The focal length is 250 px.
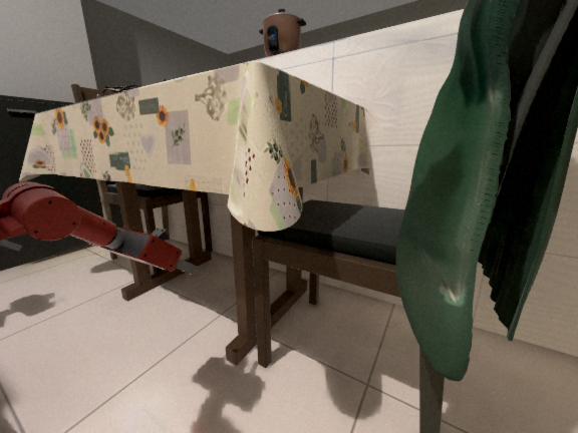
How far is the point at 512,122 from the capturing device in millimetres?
349

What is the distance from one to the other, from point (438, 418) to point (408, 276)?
35.3cm

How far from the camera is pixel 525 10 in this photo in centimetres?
33.0

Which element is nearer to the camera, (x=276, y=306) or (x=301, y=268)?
(x=301, y=268)

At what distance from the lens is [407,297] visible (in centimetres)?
38.4

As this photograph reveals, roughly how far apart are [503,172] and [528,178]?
14.4 cm

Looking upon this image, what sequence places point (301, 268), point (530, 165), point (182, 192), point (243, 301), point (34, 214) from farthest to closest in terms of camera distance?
point (182, 192) > point (243, 301) > point (301, 268) > point (530, 165) > point (34, 214)

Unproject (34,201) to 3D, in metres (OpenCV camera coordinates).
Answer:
(-0.280, -0.015, 0.252)

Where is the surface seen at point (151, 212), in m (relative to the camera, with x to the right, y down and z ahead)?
(-0.676, -0.012, 1.153)

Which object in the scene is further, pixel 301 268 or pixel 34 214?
pixel 301 268

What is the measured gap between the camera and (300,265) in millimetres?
590

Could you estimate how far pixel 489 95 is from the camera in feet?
1.050

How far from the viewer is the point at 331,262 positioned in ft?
1.797

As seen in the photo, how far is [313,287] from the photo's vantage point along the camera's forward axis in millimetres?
1026

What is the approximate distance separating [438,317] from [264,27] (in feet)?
4.032

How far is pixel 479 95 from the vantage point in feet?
1.082

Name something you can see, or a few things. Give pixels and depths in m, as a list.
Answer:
- brown kitchen appliance (286,31): 1.042 m
- green jacket (510,193): 0.543 m

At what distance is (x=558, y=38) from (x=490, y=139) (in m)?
0.119
